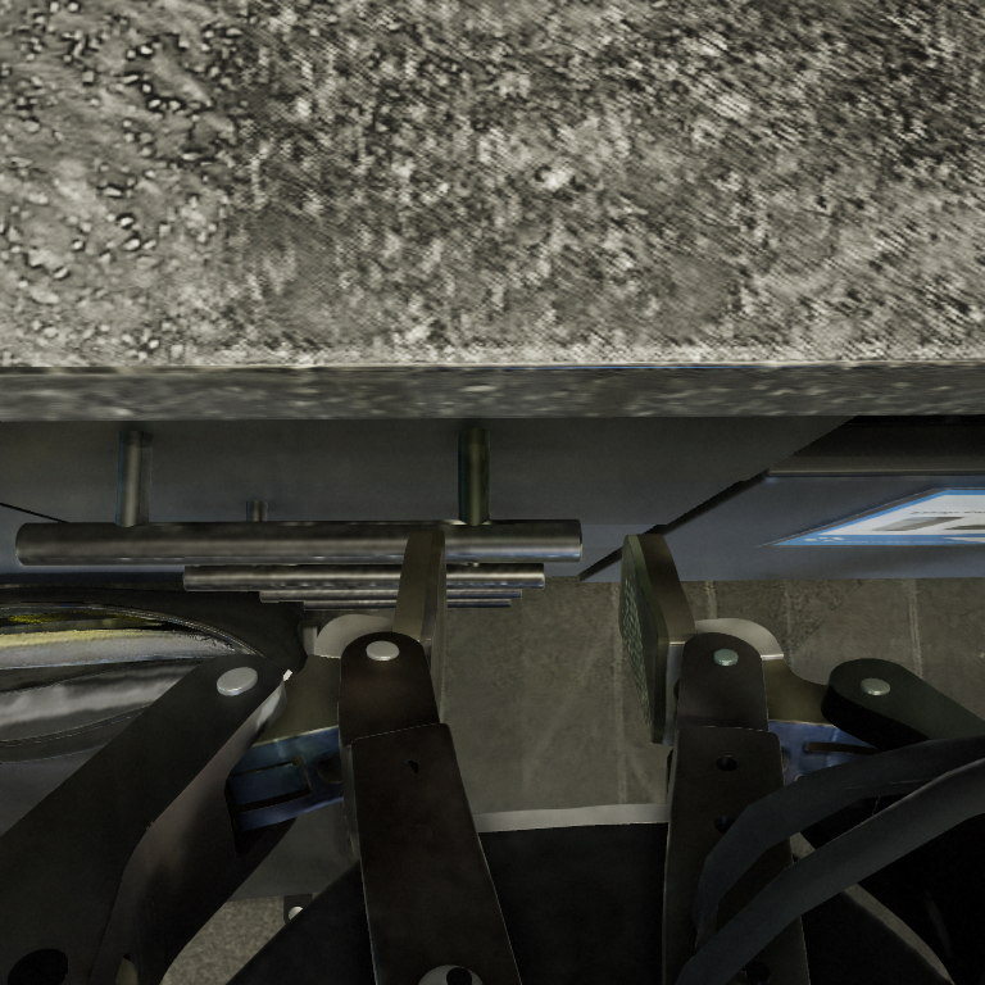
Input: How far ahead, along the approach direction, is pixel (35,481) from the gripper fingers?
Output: About 5.7 inches.
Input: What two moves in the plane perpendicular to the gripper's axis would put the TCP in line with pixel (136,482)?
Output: Left 4.2 inches and down 0.5 inches.
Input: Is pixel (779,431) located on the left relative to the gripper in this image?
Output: No.
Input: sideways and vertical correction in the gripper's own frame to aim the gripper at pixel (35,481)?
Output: Left 6.9 inches and down 1.8 inches.
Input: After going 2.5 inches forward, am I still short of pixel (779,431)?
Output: Yes.
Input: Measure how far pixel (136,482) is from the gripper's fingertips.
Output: About 5.1 inches.
